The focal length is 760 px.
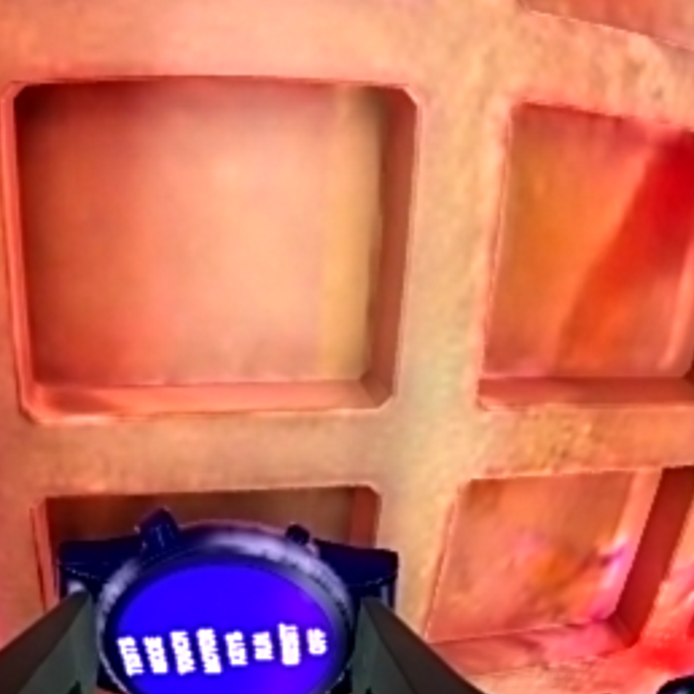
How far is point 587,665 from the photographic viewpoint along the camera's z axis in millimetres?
153

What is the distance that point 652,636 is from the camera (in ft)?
0.51

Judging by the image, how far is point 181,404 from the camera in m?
0.11

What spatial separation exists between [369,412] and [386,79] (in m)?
0.05

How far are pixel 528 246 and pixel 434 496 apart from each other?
45 mm

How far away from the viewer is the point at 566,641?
0.519 ft

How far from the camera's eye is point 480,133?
105 millimetres

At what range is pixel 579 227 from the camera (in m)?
0.13

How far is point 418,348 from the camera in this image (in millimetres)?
114

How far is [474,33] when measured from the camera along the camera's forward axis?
0.327ft

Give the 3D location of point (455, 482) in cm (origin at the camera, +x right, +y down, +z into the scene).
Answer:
(1.8, 2.2, 12.5)

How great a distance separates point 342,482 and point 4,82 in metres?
0.08

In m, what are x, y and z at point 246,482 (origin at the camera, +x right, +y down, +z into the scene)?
(-0.015, 0.021, 0.115)

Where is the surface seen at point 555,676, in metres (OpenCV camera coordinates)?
(0.048, 0.069, 0.152)

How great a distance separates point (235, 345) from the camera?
0.12 m

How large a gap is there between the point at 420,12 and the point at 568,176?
0.04 metres
